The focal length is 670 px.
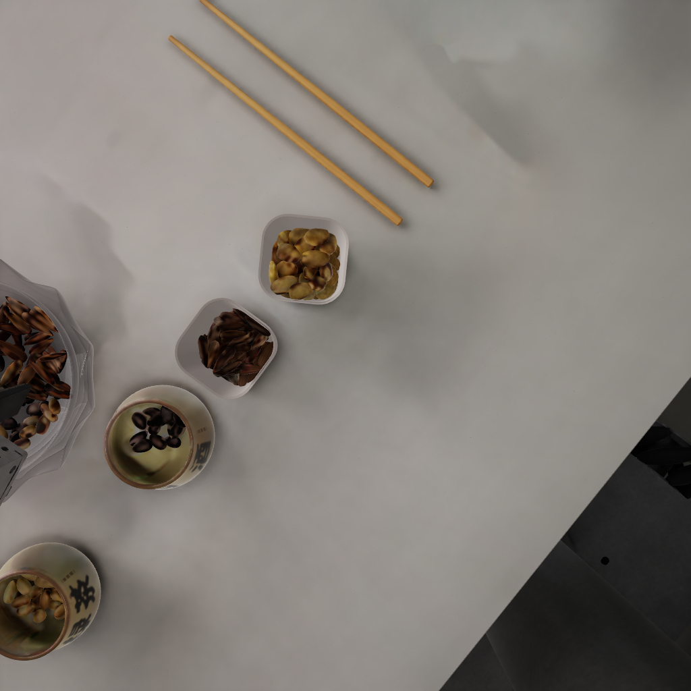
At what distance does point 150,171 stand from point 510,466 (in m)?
0.38

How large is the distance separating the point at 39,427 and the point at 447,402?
1.061ft

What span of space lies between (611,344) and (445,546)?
0.21 m

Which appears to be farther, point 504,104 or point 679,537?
point 679,537

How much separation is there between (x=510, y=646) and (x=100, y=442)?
0.46 meters

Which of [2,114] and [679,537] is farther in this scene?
[679,537]

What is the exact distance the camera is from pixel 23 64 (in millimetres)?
540

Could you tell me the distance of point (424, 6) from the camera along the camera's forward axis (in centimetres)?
54.2

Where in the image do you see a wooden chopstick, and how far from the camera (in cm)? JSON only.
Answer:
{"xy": [349, 118], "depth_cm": 53.5}

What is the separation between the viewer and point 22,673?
542mm

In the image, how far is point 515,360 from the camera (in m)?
0.54

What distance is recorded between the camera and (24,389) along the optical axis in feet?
1.60

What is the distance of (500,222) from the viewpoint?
1.783 feet

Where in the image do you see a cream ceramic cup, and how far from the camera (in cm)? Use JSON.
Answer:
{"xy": [141, 467], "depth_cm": 52.8}

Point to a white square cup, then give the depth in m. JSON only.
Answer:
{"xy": [183, 359], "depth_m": 0.491}

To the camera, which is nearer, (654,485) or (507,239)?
(507,239)

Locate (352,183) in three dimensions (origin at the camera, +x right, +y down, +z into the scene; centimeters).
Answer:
(0.6, -13.1, 53.5)

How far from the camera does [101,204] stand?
54.1 centimetres

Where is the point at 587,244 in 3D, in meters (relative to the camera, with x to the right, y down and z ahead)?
(0.198, -0.082, 0.544)

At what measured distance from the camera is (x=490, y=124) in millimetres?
543
